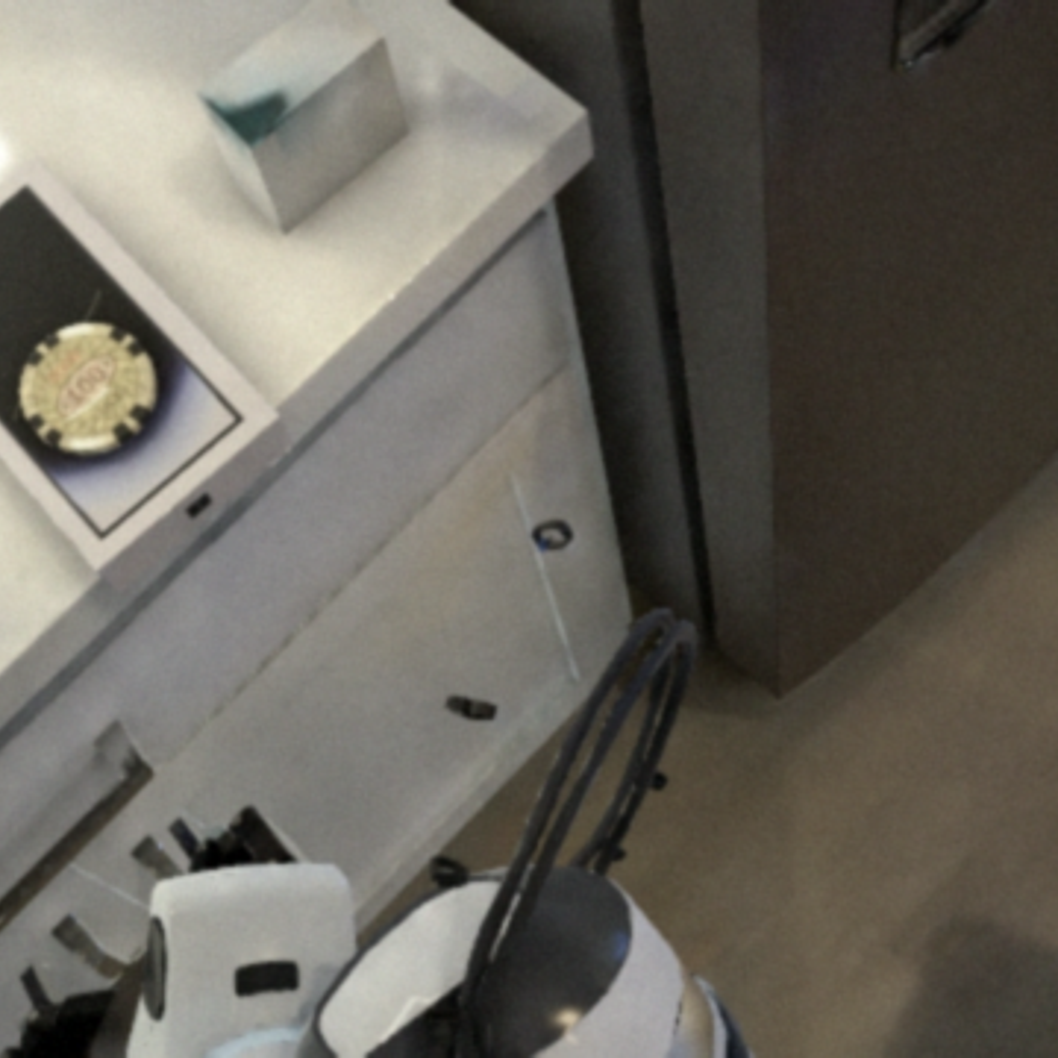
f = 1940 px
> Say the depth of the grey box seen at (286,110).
Maybe 79.0 centimeters.
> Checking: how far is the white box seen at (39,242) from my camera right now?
It's 84.0 centimeters away.
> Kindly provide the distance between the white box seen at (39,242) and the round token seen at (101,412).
approx 9.3 centimeters
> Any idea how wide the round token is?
The round token: about 5.8 centimeters.
